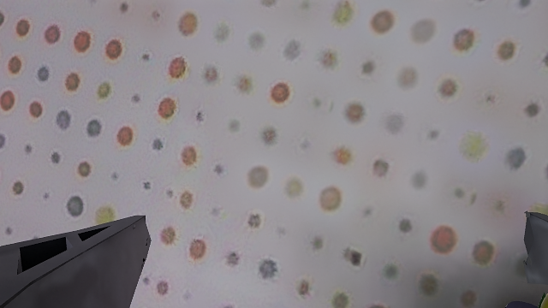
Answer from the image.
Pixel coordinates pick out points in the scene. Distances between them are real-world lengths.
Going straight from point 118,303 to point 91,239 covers 1.0 cm.
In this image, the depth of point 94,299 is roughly 6.1 cm.
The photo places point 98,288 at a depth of 6.2 cm.
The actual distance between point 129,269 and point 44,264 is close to 2.2 cm.
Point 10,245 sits 6.2 cm from the camera.
